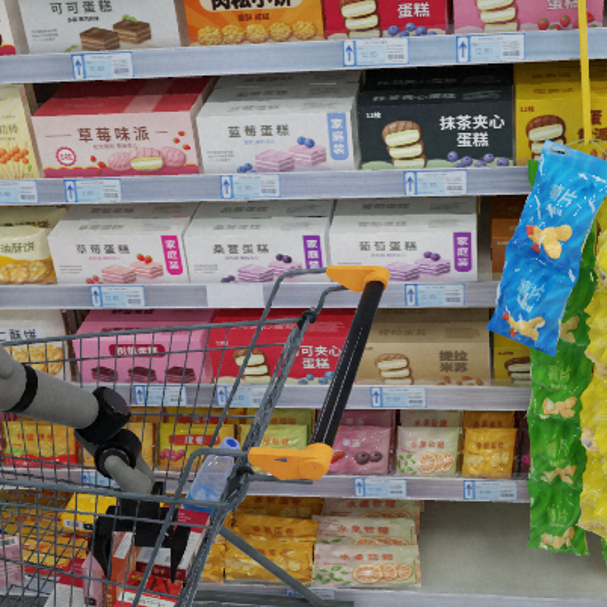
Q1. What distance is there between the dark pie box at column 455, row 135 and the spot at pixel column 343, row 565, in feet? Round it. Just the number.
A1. 3

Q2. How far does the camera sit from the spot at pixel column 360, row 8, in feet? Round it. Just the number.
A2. 5

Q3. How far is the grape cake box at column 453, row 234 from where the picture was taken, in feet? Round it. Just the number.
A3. 5

